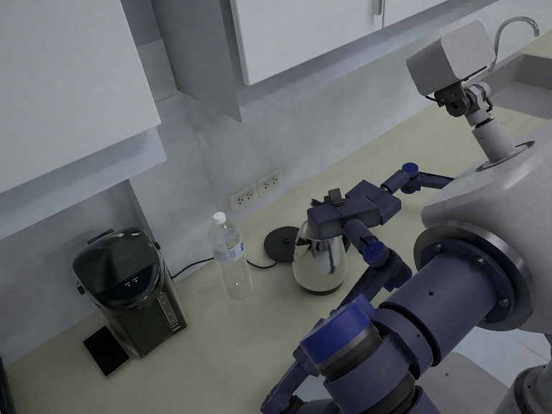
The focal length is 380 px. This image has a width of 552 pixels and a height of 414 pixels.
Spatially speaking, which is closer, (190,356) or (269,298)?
(190,356)

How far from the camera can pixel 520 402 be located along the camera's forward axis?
0.785 metres

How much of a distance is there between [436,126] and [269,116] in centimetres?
91.1

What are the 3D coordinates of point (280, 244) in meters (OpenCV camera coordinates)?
(0.016, 0.127, 1.291)

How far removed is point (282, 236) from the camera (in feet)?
4.327

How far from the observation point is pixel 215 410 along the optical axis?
92.0cm

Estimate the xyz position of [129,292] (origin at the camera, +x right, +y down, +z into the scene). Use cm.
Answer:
(-33.2, 19.2, 86.8)

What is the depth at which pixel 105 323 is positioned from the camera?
1.149 metres

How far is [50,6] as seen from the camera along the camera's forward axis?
1.508 ft

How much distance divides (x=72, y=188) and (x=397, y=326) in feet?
1.709

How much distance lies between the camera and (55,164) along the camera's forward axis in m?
0.542

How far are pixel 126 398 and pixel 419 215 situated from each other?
1.061 meters

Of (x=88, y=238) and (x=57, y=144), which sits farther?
(x=88, y=238)

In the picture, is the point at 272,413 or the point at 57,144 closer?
the point at 57,144

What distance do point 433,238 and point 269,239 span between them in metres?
0.816

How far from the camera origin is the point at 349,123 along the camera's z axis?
1594 millimetres

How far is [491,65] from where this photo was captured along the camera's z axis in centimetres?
213.5
